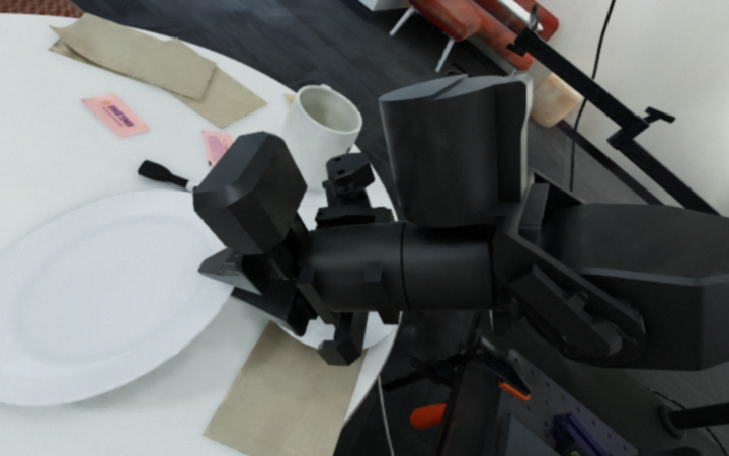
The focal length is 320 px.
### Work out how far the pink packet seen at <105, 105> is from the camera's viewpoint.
380 mm

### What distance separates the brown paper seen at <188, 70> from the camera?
474 mm

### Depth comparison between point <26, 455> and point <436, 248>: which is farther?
point <26, 455>

